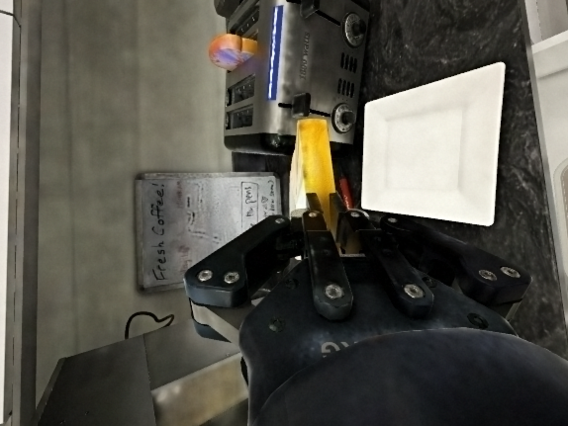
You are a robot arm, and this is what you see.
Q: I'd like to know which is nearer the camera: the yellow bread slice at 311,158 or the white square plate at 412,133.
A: The yellow bread slice is nearer.
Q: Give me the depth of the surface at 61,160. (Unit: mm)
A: I'd estimate 484 mm.
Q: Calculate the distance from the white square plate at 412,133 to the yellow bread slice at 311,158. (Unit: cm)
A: 25.1 cm or so.
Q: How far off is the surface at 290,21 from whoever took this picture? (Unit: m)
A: 0.297 m, roughly.
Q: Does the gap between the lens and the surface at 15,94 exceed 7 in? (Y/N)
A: Y
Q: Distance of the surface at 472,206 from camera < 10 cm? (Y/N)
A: N
